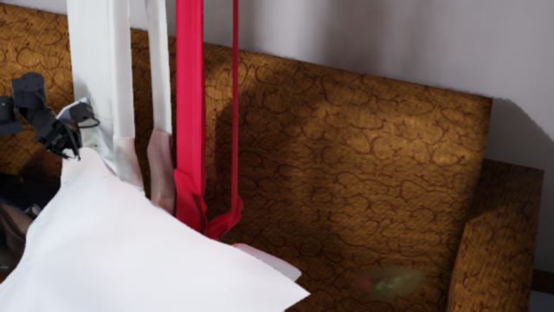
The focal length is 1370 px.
| viewer distance to the spot at pixel (x=219, y=285) (m) | 2.8 |
| viewer distance to the spot at pixel (x=101, y=278) (m) | 2.8 |
| viewer distance to the spot at pixel (x=125, y=191) (m) | 2.9 |
